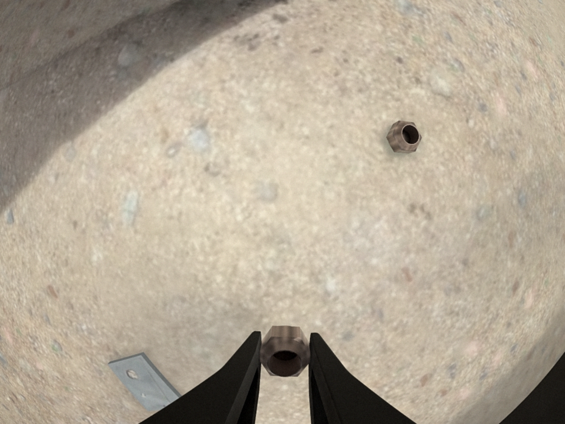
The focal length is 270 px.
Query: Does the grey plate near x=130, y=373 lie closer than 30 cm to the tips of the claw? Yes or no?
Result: yes
